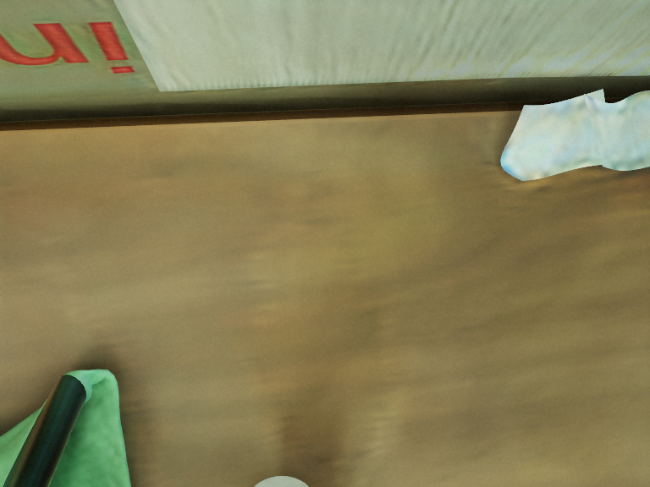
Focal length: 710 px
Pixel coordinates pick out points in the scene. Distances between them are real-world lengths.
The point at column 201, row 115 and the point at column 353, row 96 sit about 4 cm from each other.
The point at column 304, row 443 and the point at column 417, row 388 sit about 4 cm from each other.
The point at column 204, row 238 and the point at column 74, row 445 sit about 7 cm from each other.
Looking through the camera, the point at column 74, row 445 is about 19 cm away.
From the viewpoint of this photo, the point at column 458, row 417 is 20 cm away.
